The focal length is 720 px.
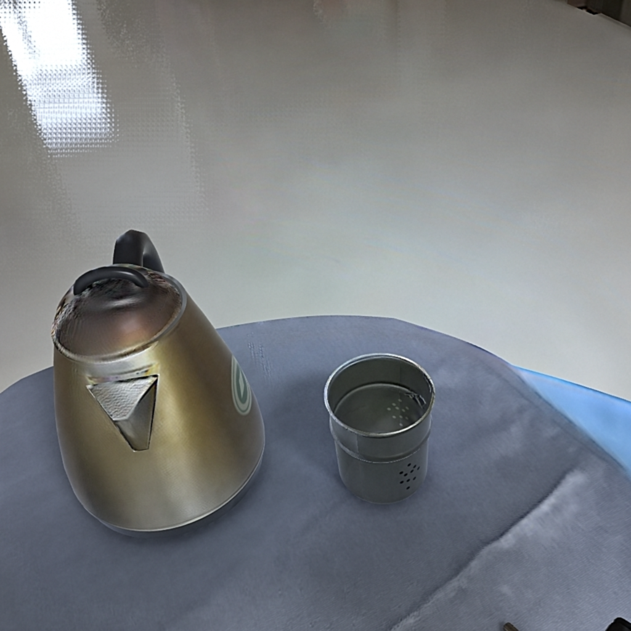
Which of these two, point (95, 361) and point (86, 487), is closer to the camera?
point (95, 361)

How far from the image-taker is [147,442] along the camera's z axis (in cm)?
50.2

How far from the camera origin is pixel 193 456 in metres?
0.544

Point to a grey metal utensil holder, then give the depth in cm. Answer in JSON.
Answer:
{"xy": [389, 404], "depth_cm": 62.8}

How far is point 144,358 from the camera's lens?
494mm

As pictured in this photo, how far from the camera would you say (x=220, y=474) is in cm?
56.8

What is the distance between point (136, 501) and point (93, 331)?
0.489 feet

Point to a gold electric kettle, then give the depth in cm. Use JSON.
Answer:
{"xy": [195, 426], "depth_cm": 53.4}

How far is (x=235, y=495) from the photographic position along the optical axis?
59.5cm

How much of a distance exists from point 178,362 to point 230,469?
11.4 cm

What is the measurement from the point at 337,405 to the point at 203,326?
138 millimetres

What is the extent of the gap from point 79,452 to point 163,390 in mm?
92

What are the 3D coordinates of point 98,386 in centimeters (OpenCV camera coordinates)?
(-14.7, 4.8, 48.6)

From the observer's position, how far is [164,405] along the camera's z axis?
514 millimetres

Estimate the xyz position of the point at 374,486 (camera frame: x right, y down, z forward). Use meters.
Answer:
(0.048, 0.138, 0.582)

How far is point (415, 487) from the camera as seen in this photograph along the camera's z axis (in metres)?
0.597

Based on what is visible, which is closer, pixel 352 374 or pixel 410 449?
pixel 410 449

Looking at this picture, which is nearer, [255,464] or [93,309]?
[93,309]

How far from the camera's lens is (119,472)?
536mm
